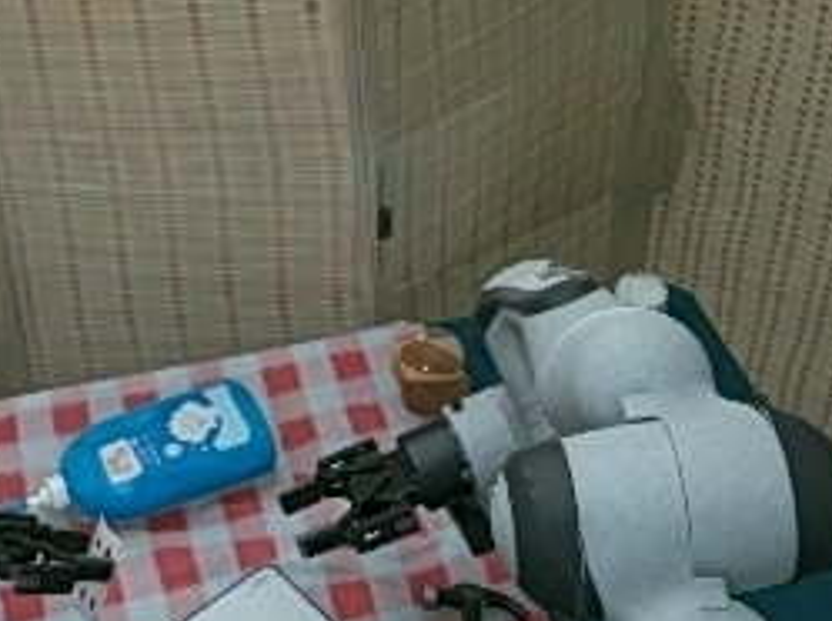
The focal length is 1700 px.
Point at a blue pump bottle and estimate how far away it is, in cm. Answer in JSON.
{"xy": [208, 435], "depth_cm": 185.1}
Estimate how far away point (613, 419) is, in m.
1.090
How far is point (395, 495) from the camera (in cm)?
148.8
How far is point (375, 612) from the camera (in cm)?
174.7
